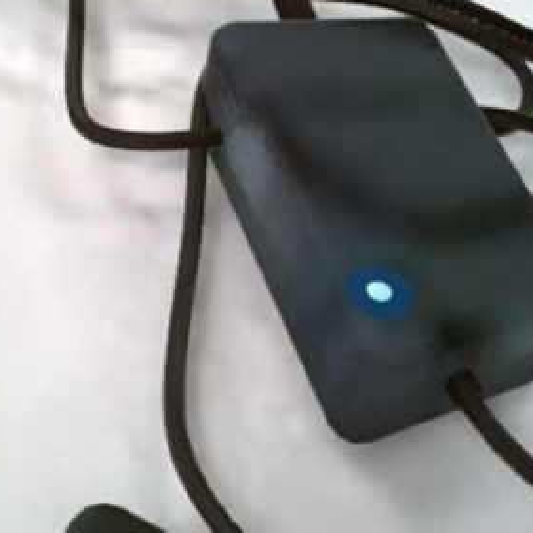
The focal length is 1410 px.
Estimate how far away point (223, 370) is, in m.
0.27
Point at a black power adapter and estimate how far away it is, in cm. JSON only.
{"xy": [335, 143], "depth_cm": 28.0}
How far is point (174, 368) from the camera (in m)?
0.26
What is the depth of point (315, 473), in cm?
25.9
